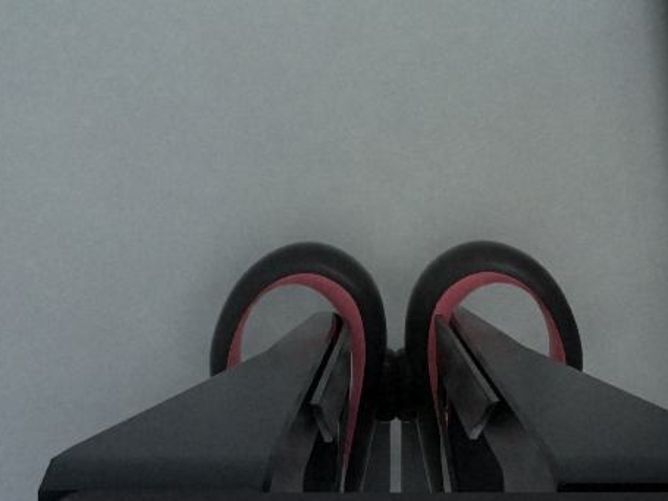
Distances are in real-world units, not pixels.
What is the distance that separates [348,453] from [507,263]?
43 mm

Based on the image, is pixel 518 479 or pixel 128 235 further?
pixel 128 235

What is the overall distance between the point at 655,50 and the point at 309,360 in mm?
114

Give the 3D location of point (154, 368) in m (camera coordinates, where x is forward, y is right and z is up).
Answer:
(0.192, -0.040, -0.026)

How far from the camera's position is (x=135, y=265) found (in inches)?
7.37

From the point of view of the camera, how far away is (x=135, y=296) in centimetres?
18.9

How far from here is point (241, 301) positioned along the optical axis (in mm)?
143

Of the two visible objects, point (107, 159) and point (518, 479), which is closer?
point (518, 479)

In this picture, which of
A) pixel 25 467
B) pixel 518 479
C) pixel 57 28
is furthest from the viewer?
pixel 25 467

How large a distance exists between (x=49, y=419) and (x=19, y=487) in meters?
0.018

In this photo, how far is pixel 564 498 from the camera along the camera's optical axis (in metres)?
0.072

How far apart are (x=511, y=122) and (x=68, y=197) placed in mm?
96

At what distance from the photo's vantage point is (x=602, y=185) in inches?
7.31

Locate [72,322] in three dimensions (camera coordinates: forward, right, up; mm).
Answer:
(190, -57, -16)

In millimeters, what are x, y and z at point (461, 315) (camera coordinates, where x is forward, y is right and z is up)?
(142, 21, -11)

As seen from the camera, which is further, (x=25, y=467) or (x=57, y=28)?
(x=25, y=467)

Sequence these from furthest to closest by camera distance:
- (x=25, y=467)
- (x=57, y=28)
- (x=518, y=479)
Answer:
(x=25, y=467) > (x=57, y=28) > (x=518, y=479)

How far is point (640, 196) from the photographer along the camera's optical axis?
18.6cm

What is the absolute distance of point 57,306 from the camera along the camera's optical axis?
18.9cm

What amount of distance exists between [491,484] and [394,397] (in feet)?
0.076

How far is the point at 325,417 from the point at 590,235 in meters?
0.109

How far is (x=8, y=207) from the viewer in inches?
7.24

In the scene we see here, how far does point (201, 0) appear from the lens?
0.575 feet
